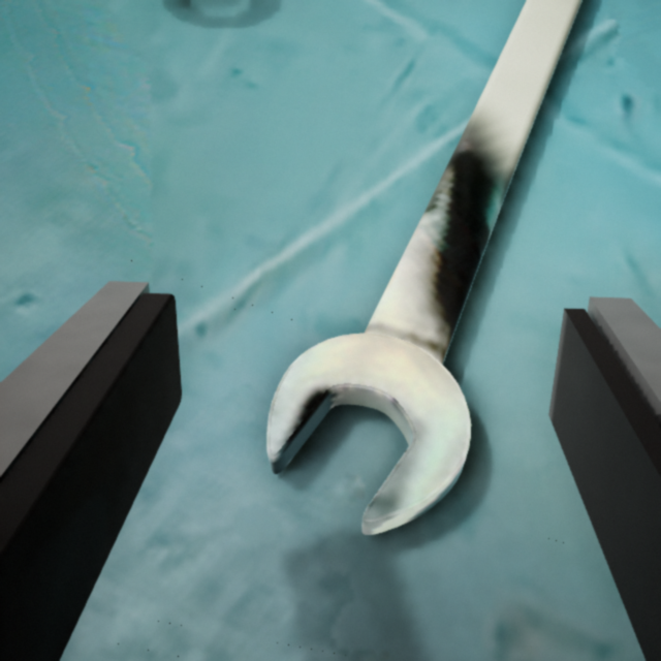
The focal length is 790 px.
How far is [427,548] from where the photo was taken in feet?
0.340

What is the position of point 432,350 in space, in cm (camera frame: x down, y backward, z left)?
(0.3, -11.3, -1.5)

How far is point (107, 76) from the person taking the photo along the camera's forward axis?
153mm

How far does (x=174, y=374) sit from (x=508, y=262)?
67 millimetres

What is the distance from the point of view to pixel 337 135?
0.144 meters

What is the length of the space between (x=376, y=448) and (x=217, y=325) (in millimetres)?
32

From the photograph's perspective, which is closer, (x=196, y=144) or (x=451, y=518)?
(x=451, y=518)

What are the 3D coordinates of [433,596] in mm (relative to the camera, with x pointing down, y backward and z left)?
(34, -101, -13)

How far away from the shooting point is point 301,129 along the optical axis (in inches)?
5.70

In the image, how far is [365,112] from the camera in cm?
14.7

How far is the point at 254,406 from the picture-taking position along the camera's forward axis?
0.115m

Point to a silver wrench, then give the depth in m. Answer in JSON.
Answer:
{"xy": [433, 418], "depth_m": 0.106}

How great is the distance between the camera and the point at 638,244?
0.129 meters

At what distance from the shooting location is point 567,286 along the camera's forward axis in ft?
0.411

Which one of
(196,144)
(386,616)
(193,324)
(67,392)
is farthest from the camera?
(196,144)

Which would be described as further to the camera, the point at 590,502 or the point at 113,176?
the point at 113,176

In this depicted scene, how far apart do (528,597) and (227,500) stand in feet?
0.135

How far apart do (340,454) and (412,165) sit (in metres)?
0.056
